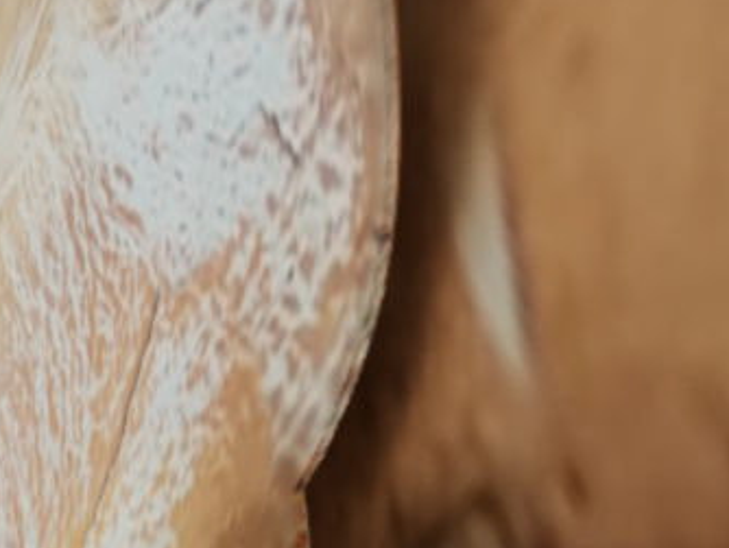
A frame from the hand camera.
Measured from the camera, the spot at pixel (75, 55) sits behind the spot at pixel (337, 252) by 0.104 m.
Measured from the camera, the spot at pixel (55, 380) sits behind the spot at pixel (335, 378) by 0.133 m.
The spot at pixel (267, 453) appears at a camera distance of 0.135 m.
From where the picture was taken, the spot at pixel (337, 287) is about 0.118 m away.
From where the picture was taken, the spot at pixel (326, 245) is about 0.122 m away.
